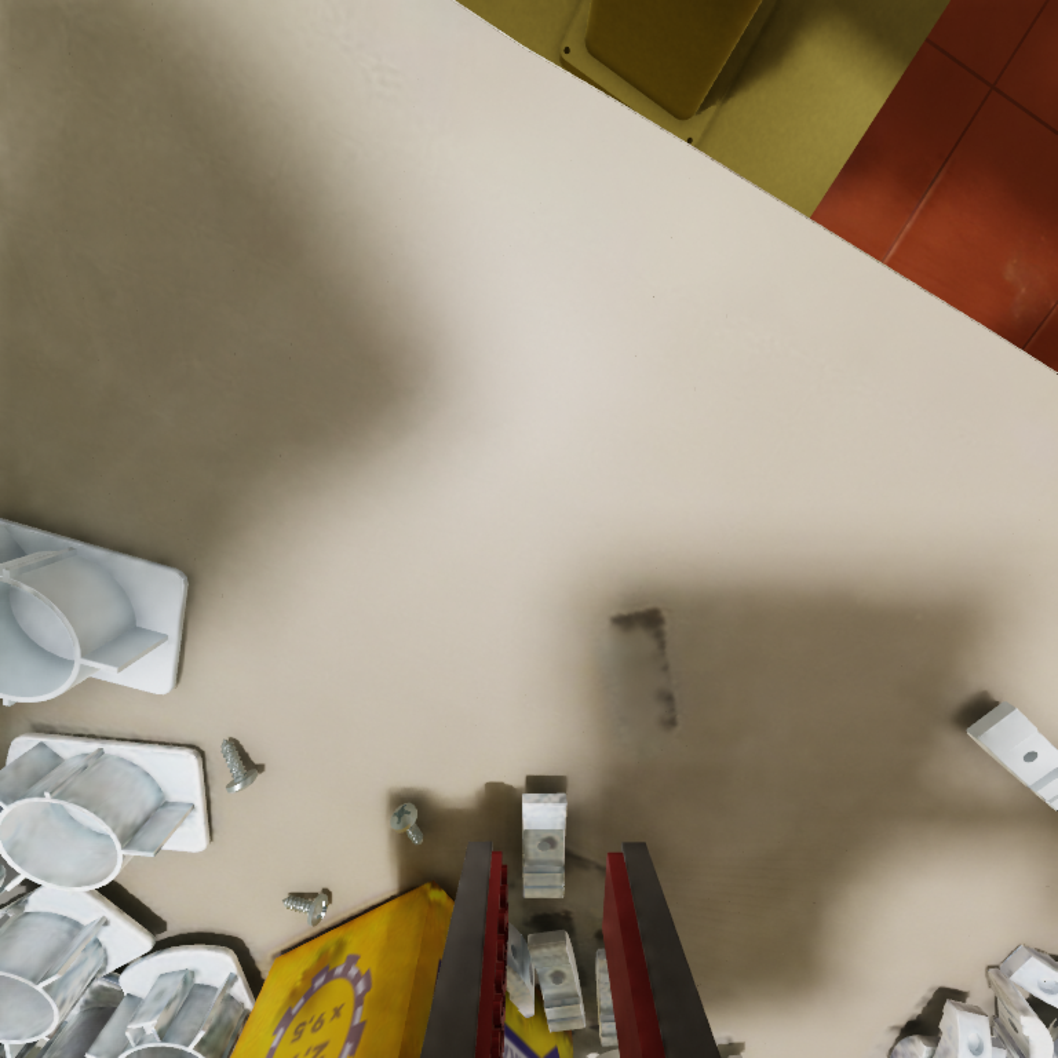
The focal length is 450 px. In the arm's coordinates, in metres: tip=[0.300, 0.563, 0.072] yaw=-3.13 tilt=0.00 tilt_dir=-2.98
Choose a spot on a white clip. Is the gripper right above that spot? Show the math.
White clip: at (564, 1013)
Spot straight below the gripper: (553, 838)
Offset right in the picture ≈ 0.003 m
Offset up in the picture ≈ -0.056 m
Picture right, in the arm's axes = (cos(yaw), sin(yaw)) = (cos(-3.13), sin(-3.13)) = (-1.000, -0.012)
Picture up, in the arm's axes = (-sin(yaw), cos(yaw)) = (0.012, -1.000)
Move = offset right · picture right + offset up · picture up = 0.003 · (-1.000, -0.012) + (-0.056) · (0.012, -1.000) = (-0.004, 0.056) m
Target = tip + move = (0.300, 0.563) + (-0.004, 0.056) = (0.296, 0.619) m
Length of the move = √((-0.004)² + 0.056²) = 0.056 m
Lined up (within 0.02 m)? 0.056 ≥ 0.02, so no
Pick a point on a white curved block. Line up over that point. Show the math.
White curved block: at (1042, 772)
Spot straight below the gripper: (553, 838)
Offset right in the picture ≈ 0.104 m
Offset up in the picture ≈ 0.018 m
Picture right, in the arm's axes = (cos(yaw), sin(yaw)) = (cos(-3.13), sin(-3.13)) = (-1.000, -0.012)
Picture up, in the arm's axes = (-sin(yaw), cos(yaw)) = (0.012, -1.000)
Move = offset right · picture right + offset up · picture up = 0.104 · (-1.000, -0.012) + 0.018 · (0.012, -1.000) = (-0.104, -0.019) m
Target = tip + move = (0.300, 0.563) + (-0.104, -0.019) = (0.196, 0.544) m
Length of the move = √((-0.104)² + (-0.019)²) = 0.106 m
Already lined up (within 0.02 m)? 0.106 ≥ 0.02, so no
